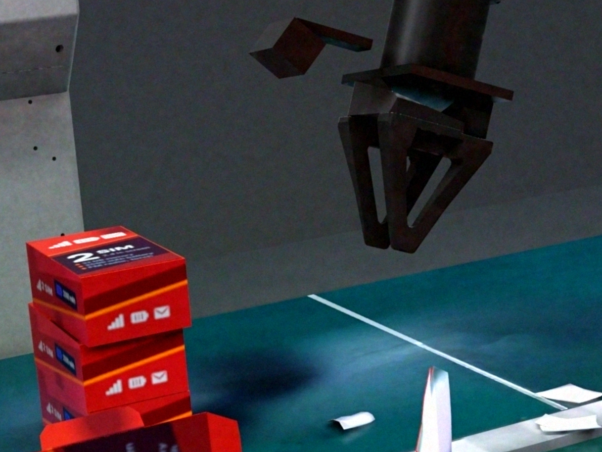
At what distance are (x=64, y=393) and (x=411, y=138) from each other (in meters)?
0.430

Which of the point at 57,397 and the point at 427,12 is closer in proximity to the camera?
the point at 427,12

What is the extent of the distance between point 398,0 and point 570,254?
0.820m

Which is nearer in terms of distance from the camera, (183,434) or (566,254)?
(183,434)

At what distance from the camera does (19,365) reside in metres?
1.388

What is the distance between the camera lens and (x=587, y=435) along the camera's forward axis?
3.685ft

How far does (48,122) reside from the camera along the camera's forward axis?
142.0 cm

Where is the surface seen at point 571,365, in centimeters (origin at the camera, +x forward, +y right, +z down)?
(127.0, 23.2, 12.0)

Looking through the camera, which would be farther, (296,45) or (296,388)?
(296,388)

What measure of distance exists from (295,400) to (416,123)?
456 mm

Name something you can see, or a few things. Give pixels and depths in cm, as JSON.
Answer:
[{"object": "closed red box", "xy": [107, 388], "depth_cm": 108.8}, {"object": "white paper scrap", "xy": [564, 393], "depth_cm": 119.7}]

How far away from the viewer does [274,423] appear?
1.186 m

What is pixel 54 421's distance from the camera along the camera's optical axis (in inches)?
46.60

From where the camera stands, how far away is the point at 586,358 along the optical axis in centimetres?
128.4

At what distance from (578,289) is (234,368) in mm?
384

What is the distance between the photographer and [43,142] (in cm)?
142.2

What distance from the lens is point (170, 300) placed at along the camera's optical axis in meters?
1.086

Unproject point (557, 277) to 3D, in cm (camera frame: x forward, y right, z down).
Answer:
(154.4, 26.9, 5.4)
